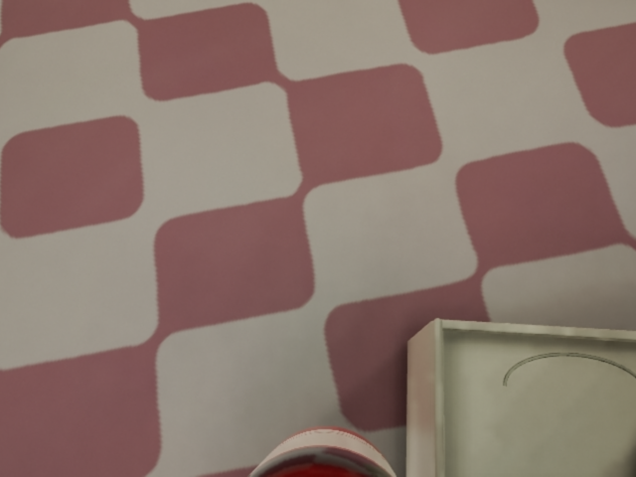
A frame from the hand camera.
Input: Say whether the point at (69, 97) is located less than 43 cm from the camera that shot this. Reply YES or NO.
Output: YES
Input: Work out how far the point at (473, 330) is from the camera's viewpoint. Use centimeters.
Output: roughly 18.2 cm
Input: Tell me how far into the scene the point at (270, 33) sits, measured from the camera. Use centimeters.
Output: roughly 31.9 cm
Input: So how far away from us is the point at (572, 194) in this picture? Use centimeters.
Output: roughly 27.5 cm
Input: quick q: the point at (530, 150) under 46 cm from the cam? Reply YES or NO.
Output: YES
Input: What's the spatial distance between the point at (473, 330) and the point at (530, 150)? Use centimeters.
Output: roughly 15.0 cm
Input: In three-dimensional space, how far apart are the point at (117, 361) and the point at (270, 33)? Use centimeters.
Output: roughly 22.2 cm
